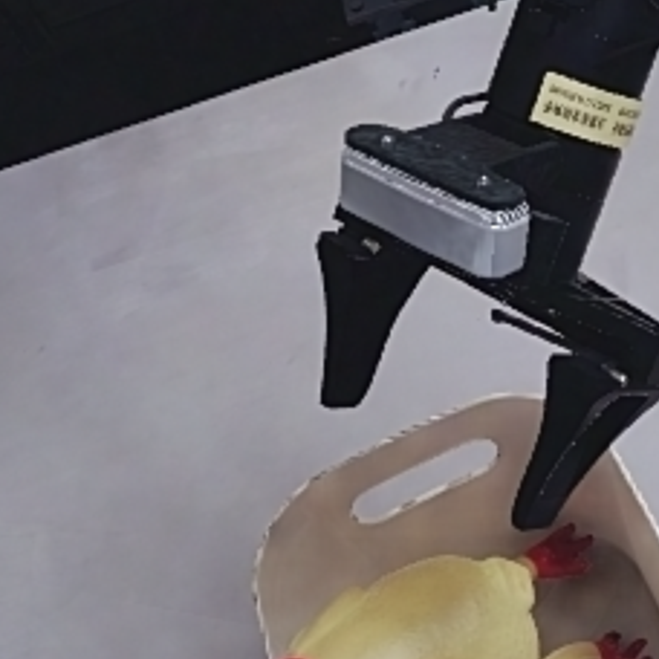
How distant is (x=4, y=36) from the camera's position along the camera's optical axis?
126.5 centimetres

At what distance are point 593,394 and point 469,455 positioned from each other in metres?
0.349

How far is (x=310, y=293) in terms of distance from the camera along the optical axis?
1063mm

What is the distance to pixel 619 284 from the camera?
3.246 feet

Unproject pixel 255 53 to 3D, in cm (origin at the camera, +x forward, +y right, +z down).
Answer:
(143.2, -6.2, -23.1)

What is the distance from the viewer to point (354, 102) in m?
1.133

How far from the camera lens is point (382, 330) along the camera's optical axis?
72.6cm

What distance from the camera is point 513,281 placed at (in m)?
0.637

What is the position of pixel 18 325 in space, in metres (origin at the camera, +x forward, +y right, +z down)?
(1.130, -0.202, -0.003)

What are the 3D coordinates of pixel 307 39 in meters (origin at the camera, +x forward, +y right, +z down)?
(1.375, -0.018, -0.234)

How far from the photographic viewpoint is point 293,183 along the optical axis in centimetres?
111.4

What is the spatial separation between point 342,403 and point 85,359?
405 mm

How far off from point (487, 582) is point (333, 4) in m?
0.692

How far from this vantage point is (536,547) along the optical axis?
87.6 centimetres

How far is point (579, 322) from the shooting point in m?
0.651
